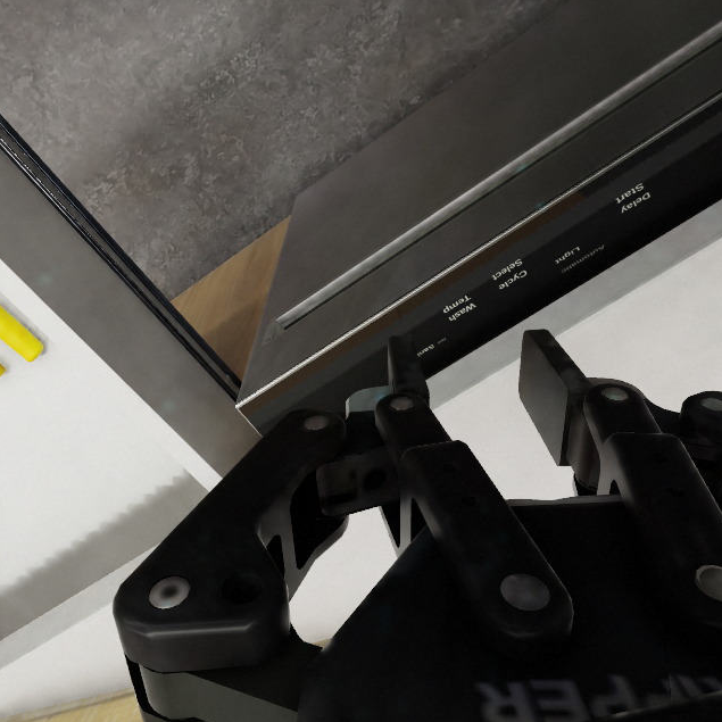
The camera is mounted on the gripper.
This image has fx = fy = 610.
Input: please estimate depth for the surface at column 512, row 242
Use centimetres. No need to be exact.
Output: 31 centimetres
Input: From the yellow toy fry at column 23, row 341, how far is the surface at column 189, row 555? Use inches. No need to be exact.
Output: 15 inches
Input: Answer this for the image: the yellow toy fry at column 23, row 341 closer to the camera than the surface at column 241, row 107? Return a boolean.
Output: True
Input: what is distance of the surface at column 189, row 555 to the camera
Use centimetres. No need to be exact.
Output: 9 centimetres
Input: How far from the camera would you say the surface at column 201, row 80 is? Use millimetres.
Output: 990 millimetres
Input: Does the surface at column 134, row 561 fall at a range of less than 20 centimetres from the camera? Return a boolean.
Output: False
